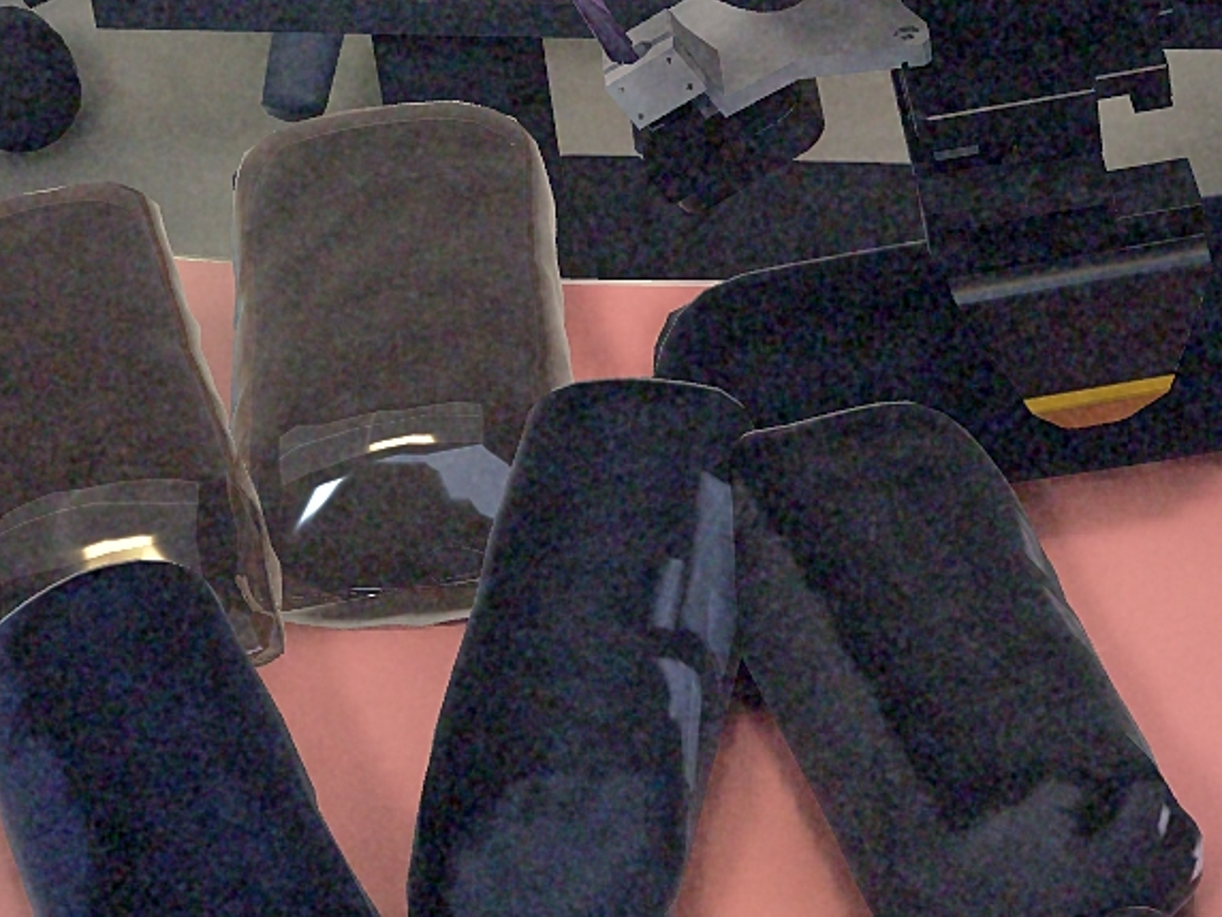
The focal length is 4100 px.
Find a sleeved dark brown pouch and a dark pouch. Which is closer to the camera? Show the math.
Sleeved dark brown pouch: pixel (357, 434), depth ≈ 99.4 cm
Dark pouch: pixel (571, 744), depth ≈ 88.2 cm
Depths: 88.2 < 99.4
Answer: dark pouch
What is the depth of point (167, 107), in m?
1.769
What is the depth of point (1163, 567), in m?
0.996
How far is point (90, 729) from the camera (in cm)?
91.4
